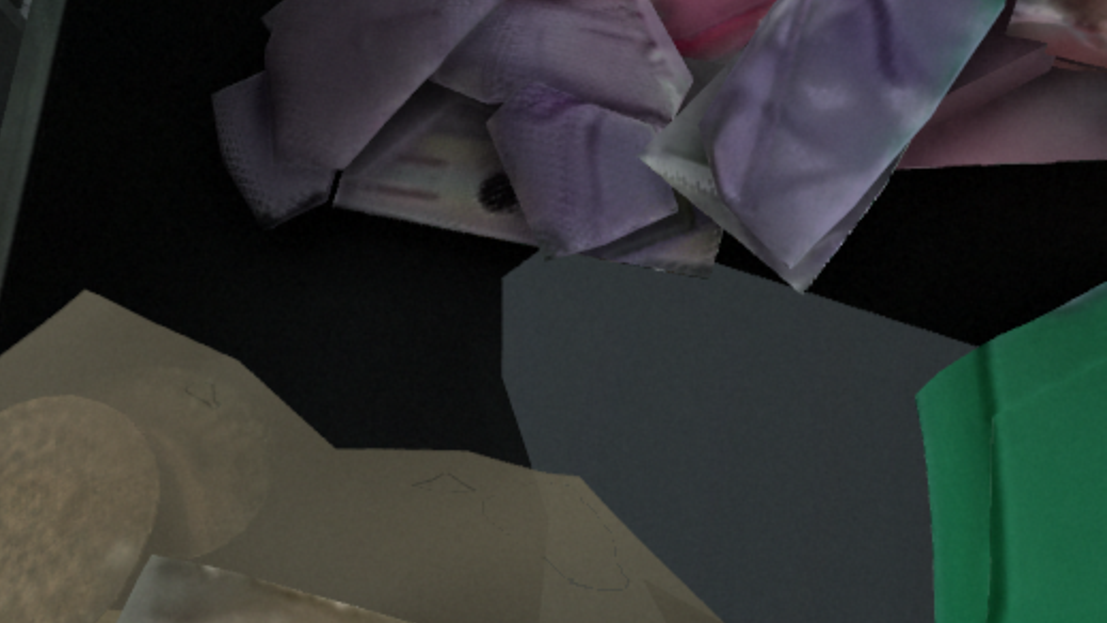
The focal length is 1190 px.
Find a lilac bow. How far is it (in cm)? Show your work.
Position in the image: (779, 163)
Endpoints: (776, 0), (924, 123)
Size in pixels = sqrt((924 - 776)**2 + (123 - 0)**2) = 192 px
Actual size ~ 3.3 cm
Distance = focal length * actual size / size in pixels = 1190 * 3.3 / 192 = 20.5 cm
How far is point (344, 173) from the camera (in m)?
0.247
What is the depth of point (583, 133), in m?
0.222
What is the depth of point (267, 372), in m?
0.240
